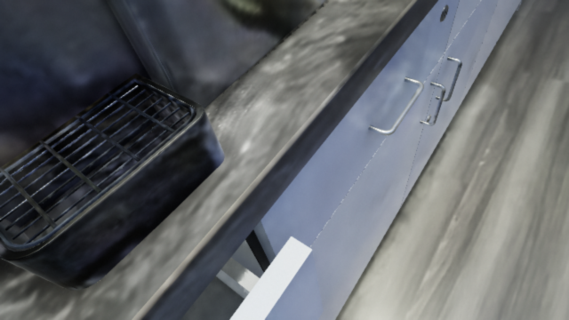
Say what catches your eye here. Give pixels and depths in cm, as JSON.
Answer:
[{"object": "drip tray grid", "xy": [101, 192], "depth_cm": 16.5}, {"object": "cupboard door", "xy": [450, 70], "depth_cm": 72.0}]

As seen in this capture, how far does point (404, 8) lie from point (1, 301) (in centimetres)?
37.7

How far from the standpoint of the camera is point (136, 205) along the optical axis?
7.16 inches

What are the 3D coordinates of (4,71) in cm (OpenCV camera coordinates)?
(-14.9, -4.7, 17.4)

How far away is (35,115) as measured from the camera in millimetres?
194

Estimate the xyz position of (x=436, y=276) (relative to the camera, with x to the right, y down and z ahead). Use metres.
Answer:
(0.455, 0.351, 0.979)

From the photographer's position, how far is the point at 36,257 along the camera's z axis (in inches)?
5.96

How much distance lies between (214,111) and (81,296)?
0.150m

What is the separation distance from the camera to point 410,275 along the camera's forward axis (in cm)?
99.3

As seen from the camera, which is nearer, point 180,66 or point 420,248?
point 180,66

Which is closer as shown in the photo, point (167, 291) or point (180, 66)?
point (167, 291)

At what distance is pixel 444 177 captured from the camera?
1.180 m

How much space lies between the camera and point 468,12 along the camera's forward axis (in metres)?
0.611

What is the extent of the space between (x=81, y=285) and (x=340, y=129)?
0.787 feet

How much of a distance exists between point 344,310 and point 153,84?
3.040 ft

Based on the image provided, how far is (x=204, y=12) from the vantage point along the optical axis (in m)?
0.223

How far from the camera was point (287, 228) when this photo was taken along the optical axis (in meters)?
0.313

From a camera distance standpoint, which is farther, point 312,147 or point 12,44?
point 312,147
